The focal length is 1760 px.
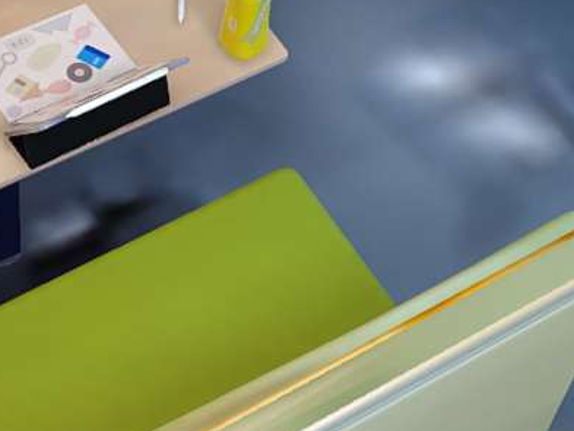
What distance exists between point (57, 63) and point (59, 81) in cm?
3.5

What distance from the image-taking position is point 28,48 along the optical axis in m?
2.715

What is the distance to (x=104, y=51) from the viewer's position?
2.727 metres

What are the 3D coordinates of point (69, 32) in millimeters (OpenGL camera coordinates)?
(-340, 285, -2742)

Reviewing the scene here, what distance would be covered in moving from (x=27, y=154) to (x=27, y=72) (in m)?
0.158

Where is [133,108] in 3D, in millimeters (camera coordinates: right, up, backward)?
(-231, 161, -2643)

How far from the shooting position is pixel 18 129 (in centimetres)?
254.8

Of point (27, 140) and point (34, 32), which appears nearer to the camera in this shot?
point (27, 140)

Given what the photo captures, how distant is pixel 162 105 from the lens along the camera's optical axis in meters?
2.676

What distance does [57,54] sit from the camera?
271.4cm

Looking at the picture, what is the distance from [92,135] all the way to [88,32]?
208 mm

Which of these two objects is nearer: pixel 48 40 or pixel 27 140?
pixel 27 140

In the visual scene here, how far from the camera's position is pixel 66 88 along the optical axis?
105.45 inches

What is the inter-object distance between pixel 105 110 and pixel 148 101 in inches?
2.95

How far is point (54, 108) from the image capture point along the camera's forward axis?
258.8cm

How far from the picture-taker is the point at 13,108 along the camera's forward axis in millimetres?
2645

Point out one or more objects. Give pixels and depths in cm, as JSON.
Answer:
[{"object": "flat sticker sheet", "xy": [31, 85], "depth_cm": 267.4}]
